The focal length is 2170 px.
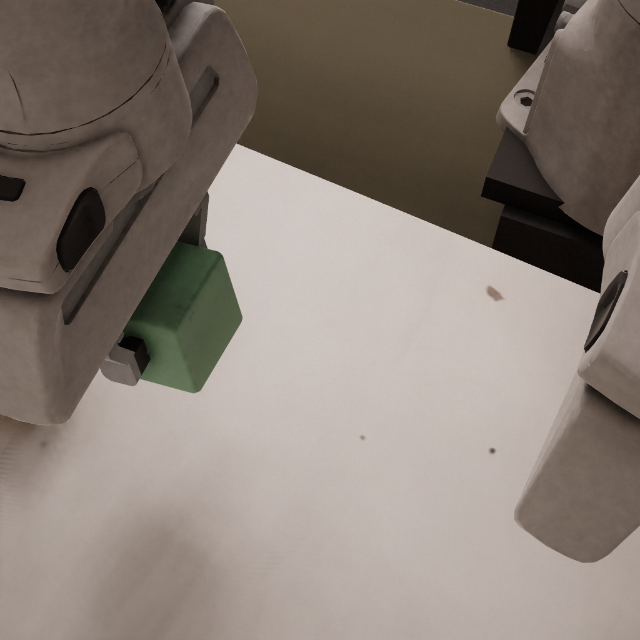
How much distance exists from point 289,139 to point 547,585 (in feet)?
1.629

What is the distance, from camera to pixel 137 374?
37.74 inches

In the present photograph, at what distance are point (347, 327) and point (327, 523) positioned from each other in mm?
122

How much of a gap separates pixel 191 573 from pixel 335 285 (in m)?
0.196

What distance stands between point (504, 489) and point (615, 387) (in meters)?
0.282

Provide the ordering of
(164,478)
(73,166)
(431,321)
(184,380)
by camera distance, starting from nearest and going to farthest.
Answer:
(73,166) < (184,380) < (164,478) < (431,321)

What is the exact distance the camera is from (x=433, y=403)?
1.084 meters

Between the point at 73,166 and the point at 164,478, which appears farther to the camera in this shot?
the point at 164,478

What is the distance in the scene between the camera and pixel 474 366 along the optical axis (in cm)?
110.3

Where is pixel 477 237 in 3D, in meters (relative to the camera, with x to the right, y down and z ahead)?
(0.101, -0.053, 1.399)

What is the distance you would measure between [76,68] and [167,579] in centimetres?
28.1

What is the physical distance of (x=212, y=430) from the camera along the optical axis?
1.056 m

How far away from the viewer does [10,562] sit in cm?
99.3

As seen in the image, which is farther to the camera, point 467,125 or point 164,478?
point 467,125

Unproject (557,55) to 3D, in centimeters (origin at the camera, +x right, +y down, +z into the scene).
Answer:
(13.6, -15.1, 124.6)

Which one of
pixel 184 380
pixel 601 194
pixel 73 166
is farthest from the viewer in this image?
pixel 601 194

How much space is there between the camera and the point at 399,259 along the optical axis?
114.4cm

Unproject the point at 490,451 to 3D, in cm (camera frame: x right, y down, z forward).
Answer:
(8.4, 6.5, 106.9)

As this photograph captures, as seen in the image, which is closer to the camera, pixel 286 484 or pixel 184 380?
pixel 184 380

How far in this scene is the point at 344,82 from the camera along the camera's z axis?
1.476m

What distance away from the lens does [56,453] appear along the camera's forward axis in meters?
1.035

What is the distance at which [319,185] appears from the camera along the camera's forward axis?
3.843 ft

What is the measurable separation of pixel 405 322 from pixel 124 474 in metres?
0.176
